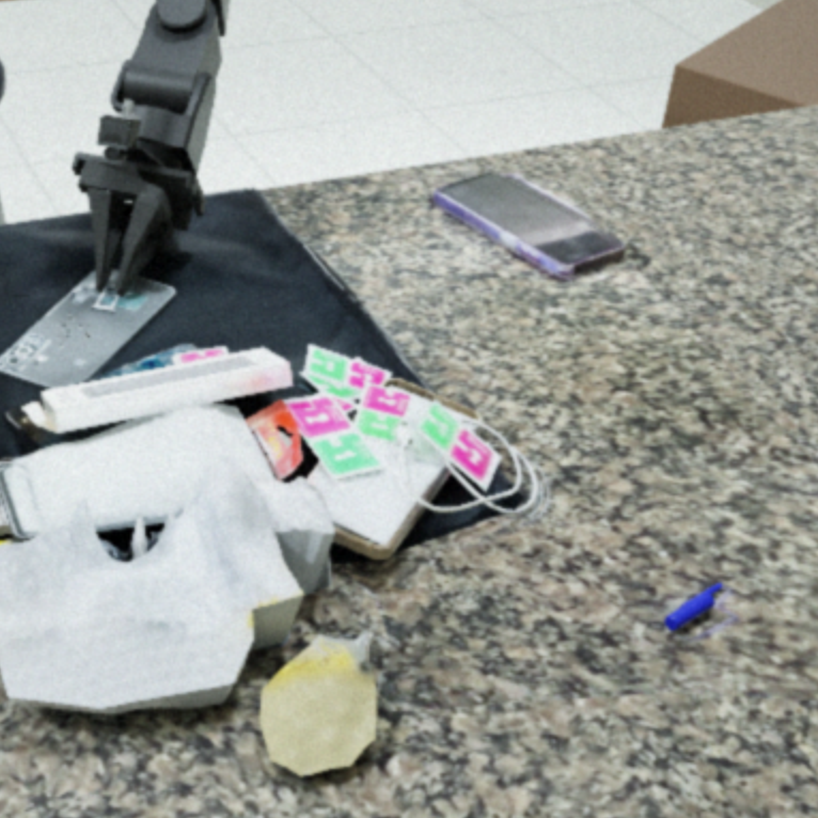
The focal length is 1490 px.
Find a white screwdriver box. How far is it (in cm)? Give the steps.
Pixel: (80, 398)
Edge pixels: (29, 416), (290, 364)
Size in pixels = √((290 - 29)² + (416 - 364)²) = 266 px
Real size ≈ 18.1 cm
Distance = focal length · real size / size in pixels = 1490 · 18.1 / 266 = 101.4 cm
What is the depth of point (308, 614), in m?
0.916
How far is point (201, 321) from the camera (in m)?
1.180
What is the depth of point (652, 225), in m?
1.358
